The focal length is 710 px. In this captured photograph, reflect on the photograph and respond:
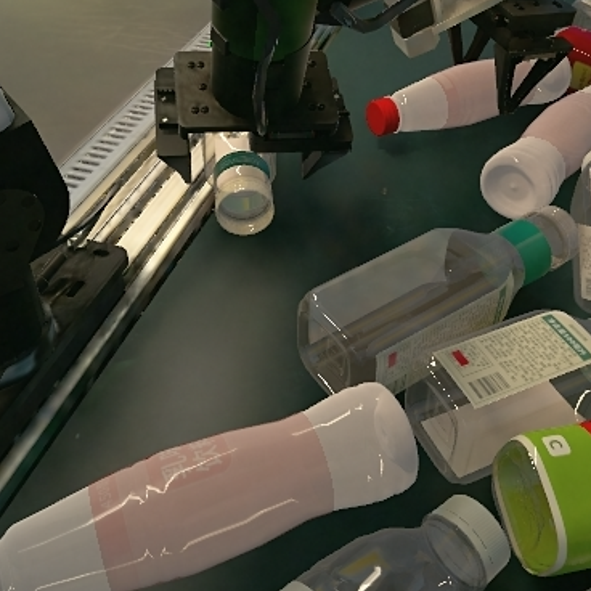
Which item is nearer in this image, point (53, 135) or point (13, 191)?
point (13, 191)

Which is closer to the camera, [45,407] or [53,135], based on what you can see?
[45,407]

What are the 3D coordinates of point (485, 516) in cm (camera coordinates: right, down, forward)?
(8.1, 9.3, 30.9)

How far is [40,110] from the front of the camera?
651 millimetres

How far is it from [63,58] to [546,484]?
63.9cm

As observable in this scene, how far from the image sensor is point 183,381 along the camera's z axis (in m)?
0.424

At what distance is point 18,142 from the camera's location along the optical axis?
0.310 m

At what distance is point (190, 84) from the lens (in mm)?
448

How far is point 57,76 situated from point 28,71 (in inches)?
1.29

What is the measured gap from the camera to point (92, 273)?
0.456 m

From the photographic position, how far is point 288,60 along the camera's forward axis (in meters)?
0.396

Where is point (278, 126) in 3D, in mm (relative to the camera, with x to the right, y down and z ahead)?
(-11, -109, 443)

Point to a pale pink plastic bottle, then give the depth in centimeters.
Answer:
(113, 516), 30.8 centimeters

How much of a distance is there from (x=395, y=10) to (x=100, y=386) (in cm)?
28.0

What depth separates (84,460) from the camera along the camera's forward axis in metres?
0.387

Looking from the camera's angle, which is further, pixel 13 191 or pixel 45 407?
pixel 45 407

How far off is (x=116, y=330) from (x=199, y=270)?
72 mm

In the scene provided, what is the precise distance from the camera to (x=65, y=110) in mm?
651
